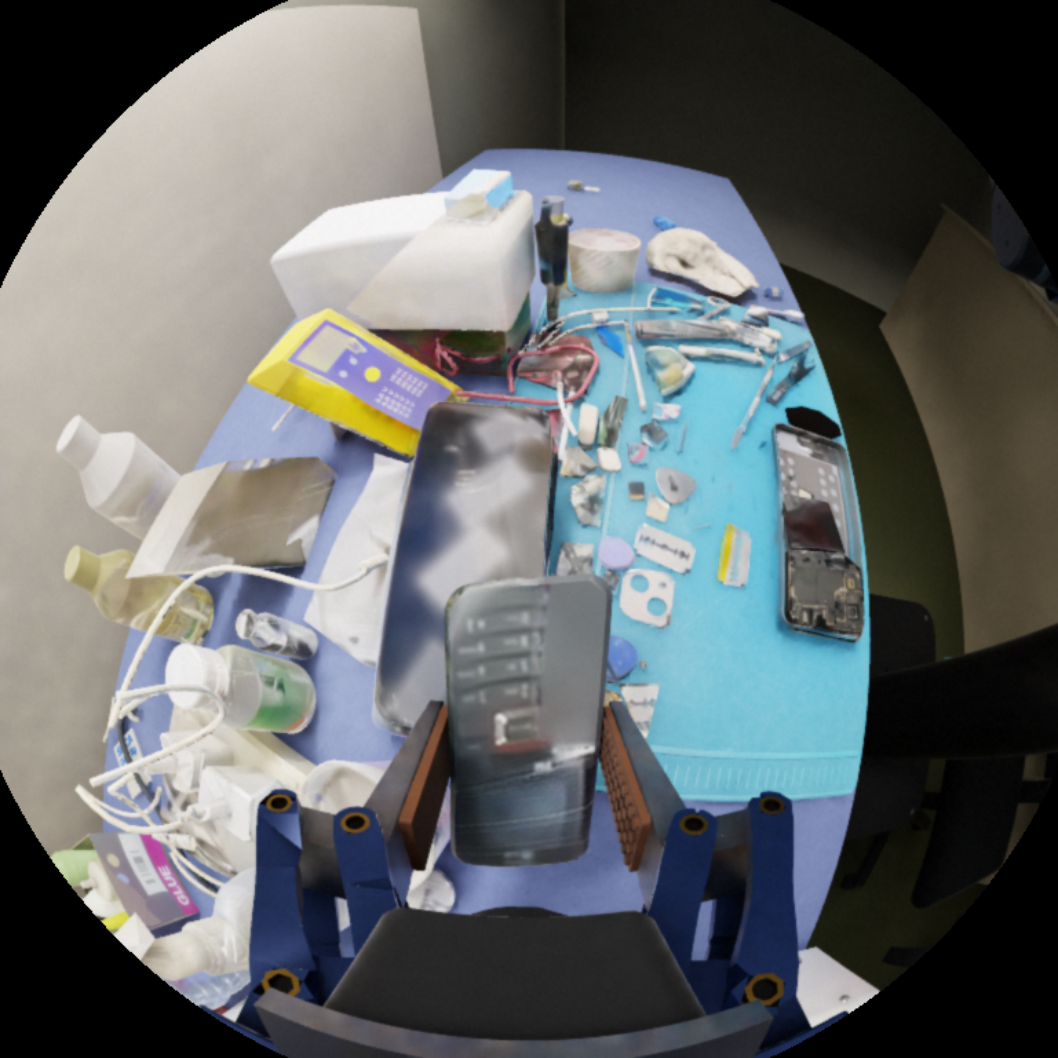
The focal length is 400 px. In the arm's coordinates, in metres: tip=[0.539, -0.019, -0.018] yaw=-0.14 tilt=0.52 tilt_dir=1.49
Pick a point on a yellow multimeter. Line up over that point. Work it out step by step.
Yellow multimeter: at (347, 387)
Going straight down, the gripper lands at: (529, 720)
Error right in the picture ≈ -0.122 m
Error up in the picture ≈ 0.193 m
Picture right, in the arm's axes = (cos(yaw), sin(yaw)) = (cos(-0.14), sin(-0.14)) = (0.990, -0.140)
Picture up, in the arm's axes = (-sin(yaw), cos(yaw)) = (0.140, 0.990)
Move = error right · picture right + error up · picture up = -0.122 · (0.990, -0.140) + 0.193 · (0.140, 0.990) = (-0.094, 0.208) m
Target = tip + move = (0.539, -0.019) + (-0.094, 0.208) = (0.445, 0.189) m
Length of the move = √((-0.094)² + 0.208²) = 0.228 m
Lined up before the move (within 0.02 m)? 0.228 ≥ 0.02, so no
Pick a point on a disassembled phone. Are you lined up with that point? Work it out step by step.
Disassembled phone: at (825, 502)
Going straight down, the gripper lands at: (529, 720)
Error right in the picture ≈ 0.227 m
Error up in the picture ≈ 0.133 m
Picture right, in the arm's axes = (cos(yaw), sin(yaw)) = (cos(-0.14), sin(-0.14)) = (0.990, -0.140)
Picture up, in the arm's axes = (-sin(yaw), cos(yaw)) = (0.140, 0.990)
Move = error right · picture right + error up · picture up = 0.227 · (0.990, -0.140) + 0.133 · (0.140, 0.990) = (0.243, 0.100) m
Target = tip + move = (0.539, -0.019) + (0.243, 0.100) = (0.782, 0.081) m
Length of the move = √(0.243² + 0.100²) = 0.263 m
Lined up (within 0.02 m)? 0.263 ≥ 0.02, so no
